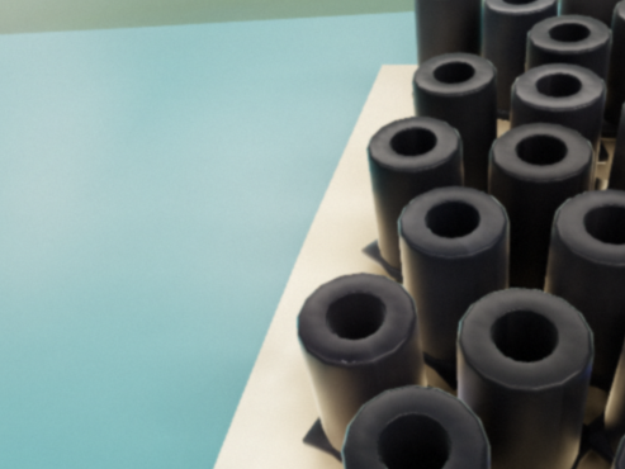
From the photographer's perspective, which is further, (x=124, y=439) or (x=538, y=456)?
(x=124, y=439)

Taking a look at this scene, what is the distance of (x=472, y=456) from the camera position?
82 mm

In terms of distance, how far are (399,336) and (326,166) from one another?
4.05 inches

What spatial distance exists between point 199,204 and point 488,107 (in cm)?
8.8

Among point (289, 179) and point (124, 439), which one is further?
point (289, 179)

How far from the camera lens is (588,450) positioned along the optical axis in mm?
111

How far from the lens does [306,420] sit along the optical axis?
131 millimetres

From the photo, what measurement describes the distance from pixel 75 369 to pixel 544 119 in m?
0.119

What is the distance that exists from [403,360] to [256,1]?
0.248m

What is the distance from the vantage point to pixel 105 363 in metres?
0.155

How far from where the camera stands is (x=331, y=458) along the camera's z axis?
0.124 meters

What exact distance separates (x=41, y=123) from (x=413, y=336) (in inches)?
7.49

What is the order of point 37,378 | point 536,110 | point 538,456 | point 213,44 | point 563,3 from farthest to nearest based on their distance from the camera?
point 213,44, point 563,3, point 37,378, point 536,110, point 538,456

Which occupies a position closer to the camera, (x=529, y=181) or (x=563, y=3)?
(x=529, y=181)

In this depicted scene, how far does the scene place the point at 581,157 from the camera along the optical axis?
0.119 m

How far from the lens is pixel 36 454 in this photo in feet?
0.460

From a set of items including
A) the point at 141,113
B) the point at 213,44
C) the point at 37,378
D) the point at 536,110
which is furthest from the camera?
the point at 213,44

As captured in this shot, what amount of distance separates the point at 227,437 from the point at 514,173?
0.248 feet

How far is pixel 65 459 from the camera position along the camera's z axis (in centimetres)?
13.8

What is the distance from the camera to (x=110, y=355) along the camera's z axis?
15.6 centimetres

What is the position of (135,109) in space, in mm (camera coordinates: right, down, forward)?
(-63, -45, 237)

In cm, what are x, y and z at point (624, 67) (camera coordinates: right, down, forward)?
(7.7, -4.1, 15.9)

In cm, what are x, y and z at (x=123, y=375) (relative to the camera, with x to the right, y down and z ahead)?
(-4.3, 3.2, 15.1)
